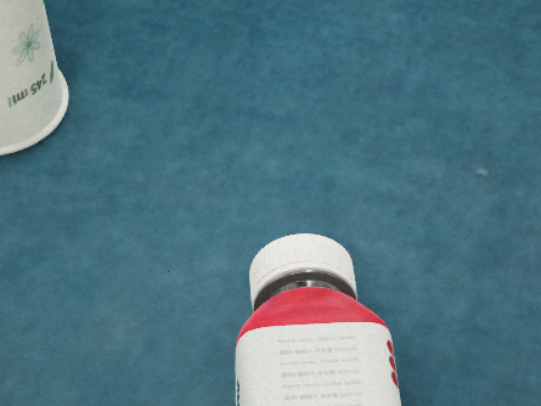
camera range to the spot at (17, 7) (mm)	1151
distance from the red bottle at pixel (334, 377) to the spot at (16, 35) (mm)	223
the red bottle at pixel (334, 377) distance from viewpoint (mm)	1028
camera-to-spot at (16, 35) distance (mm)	1158
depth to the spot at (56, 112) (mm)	1203
